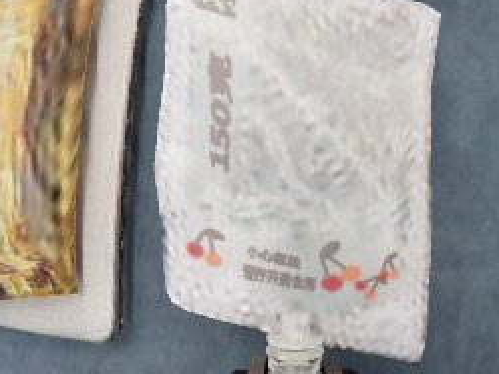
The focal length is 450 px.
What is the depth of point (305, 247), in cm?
12.9
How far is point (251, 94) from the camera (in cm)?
12.3
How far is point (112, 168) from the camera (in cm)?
19.0
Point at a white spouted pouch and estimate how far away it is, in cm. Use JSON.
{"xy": [277, 144], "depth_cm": 12.3}
